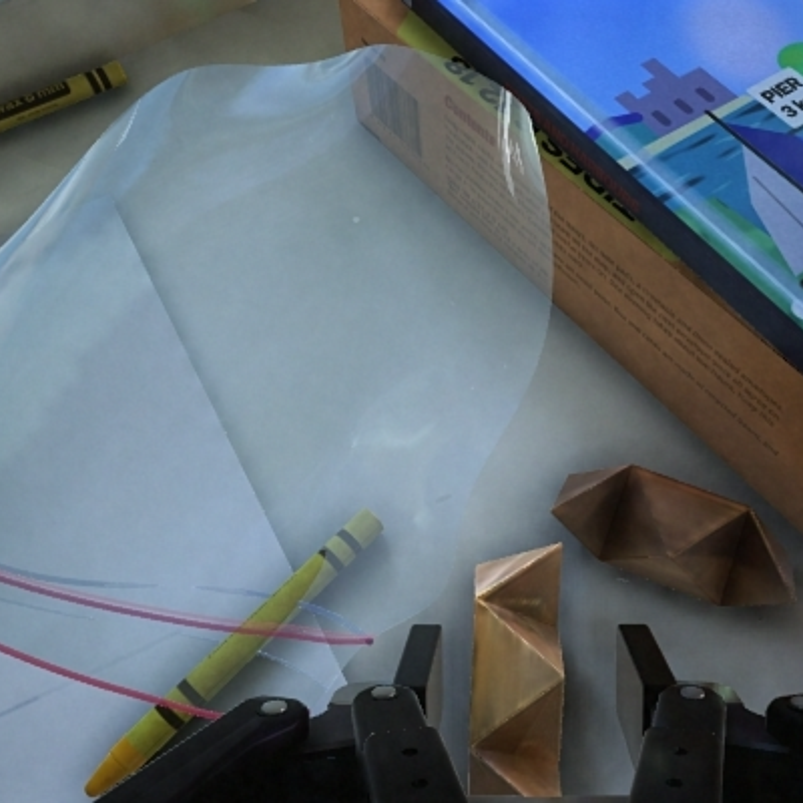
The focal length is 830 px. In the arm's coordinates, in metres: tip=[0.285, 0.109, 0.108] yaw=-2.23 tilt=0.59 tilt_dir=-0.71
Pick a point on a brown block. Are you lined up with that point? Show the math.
Brown block: at (663, 539)
Going straight down, the gripper lands at: (527, 677)
Error right in the picture ≈ 0.033 m
Error up in the picture ≈ 0.029 m
Picture right, in the arm's axes = (cos(yaw), sin(yaw)) = (cos(-2.23), sin(-2.23)) = (-0.612, -0.790)
Picture up, in the arm's axes = (-sin(yaw), cos(yaw)) = (0.790, -0.612)
Move = error right * picture right + error up * picture up = 0.033 * (-0.612, -0.790) + 0.029 * (0.790, -0.612) = (0.003, -0.044) m
Goal = tip + move = (0.285, 0.109) + (0.003, -0.044) = (0.288, 0.065) m
Length of the move = sqrt(0.003^2 + (-0.044)^2) = 0.044 m
Lined up (within 0.02 m)? 0.044 >= 0.02, so no
